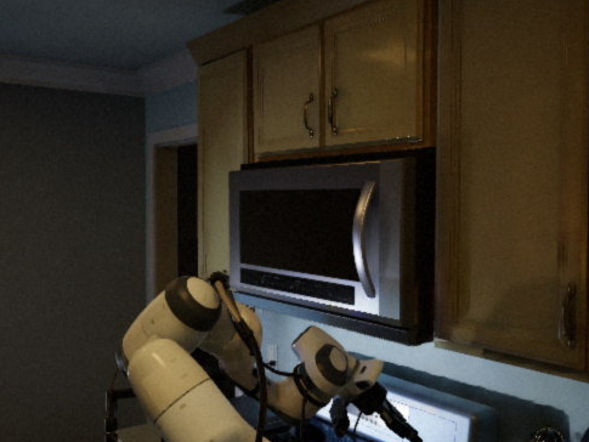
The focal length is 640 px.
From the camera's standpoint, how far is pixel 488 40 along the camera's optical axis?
1.34m

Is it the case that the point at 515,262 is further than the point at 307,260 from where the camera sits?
No

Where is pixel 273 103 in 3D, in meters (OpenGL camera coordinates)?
(-0.064, 0.363, -1.985)

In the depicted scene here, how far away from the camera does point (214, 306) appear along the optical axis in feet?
3.45

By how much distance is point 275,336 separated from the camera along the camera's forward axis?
8.428 ft

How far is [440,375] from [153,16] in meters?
1.68

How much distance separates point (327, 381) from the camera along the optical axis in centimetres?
128.9

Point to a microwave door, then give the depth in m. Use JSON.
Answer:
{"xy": [290, 256], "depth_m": 1.776}

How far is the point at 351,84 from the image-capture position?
169.3cm

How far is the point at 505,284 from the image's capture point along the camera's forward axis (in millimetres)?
1319

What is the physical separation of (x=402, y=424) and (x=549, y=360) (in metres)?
0.34

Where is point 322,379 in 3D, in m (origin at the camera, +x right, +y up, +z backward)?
(0.056, -0.319, -1.290)

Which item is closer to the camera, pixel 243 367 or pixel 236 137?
pixel 243 367

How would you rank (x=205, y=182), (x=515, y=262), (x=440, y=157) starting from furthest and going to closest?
(x=205, y=182), (x=440, y=157), (x=515, y=262)

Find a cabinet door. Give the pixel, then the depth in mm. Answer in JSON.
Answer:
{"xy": [510, 210], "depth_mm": 1308}

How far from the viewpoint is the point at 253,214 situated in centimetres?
192.8

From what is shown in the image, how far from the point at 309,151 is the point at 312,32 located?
0.33 m

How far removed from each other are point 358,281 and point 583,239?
53.9 cm

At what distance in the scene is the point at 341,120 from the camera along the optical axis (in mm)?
1727
